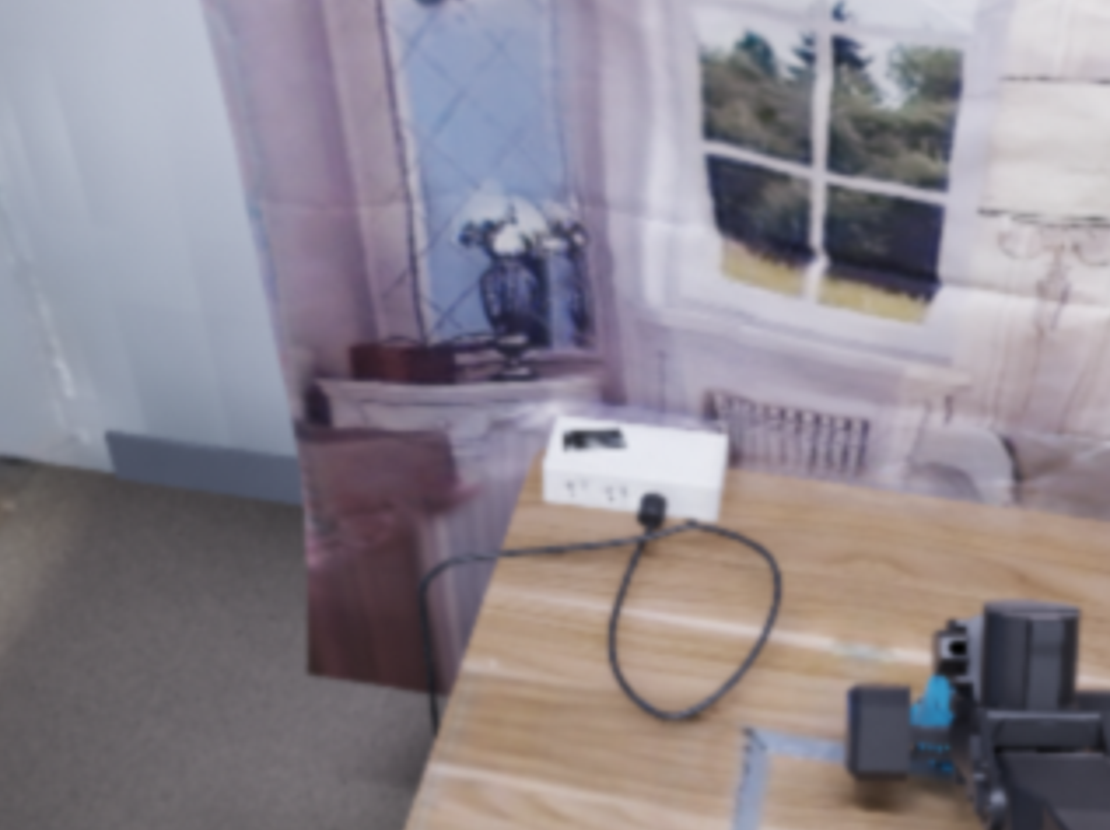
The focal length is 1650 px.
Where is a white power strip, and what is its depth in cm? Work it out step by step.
Pixel: (695, 492)
Edges: (543, 464), (724, 485)
Size in the image = √((724 - 543)² + (485 - 464)²) = 182 px
Actual size ≈ 14.3 cm
Distance = focal length · actual size / size in the image = 1650 · 14.3 / 182 = 129.6 cm
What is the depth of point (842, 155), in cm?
107.7
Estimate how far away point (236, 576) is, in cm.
239.9
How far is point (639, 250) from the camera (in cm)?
122.5
